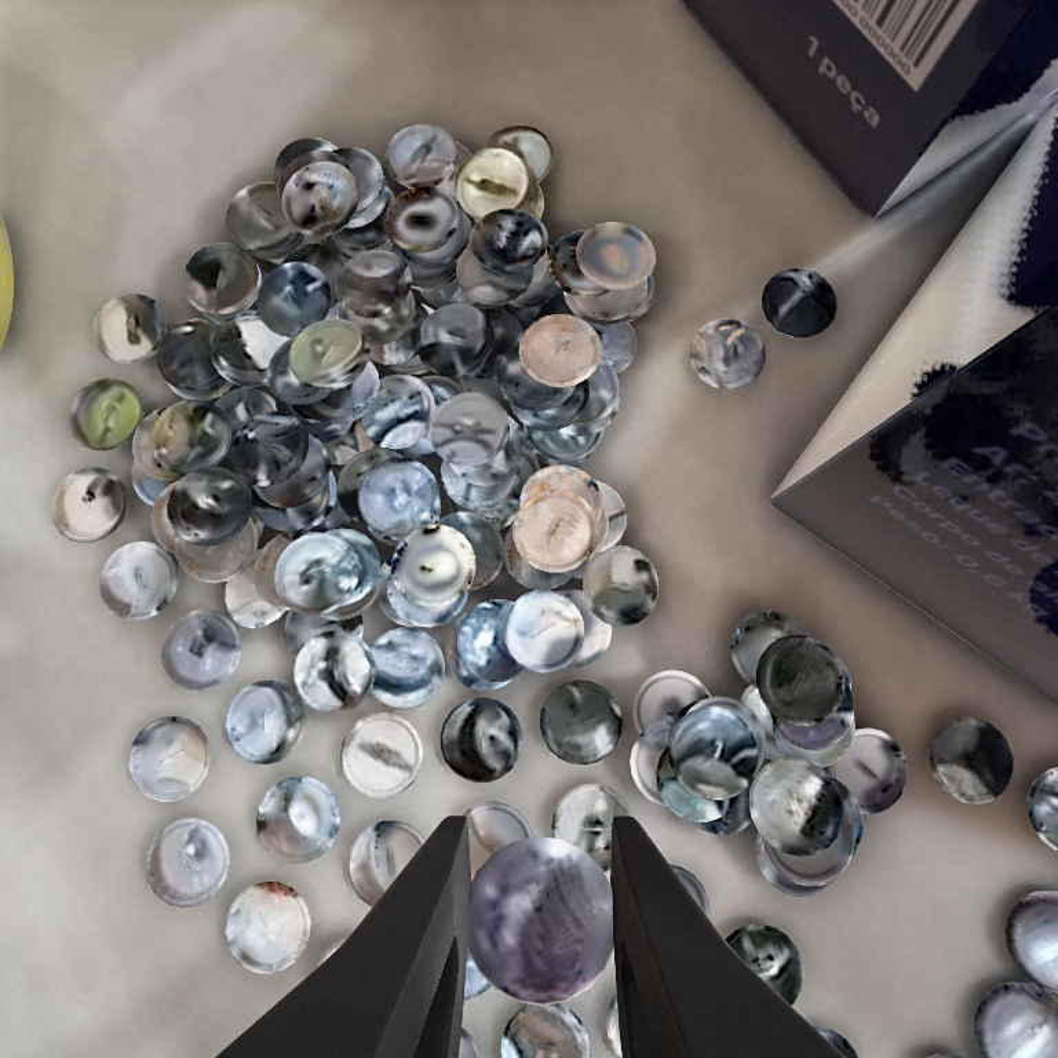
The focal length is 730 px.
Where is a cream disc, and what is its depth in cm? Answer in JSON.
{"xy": [509, 188], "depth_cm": 19.8}
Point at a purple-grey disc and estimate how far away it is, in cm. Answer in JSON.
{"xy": [511, 941], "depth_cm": 9.9}
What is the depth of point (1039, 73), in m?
0.181
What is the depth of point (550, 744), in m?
0.179
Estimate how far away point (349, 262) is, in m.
0.192
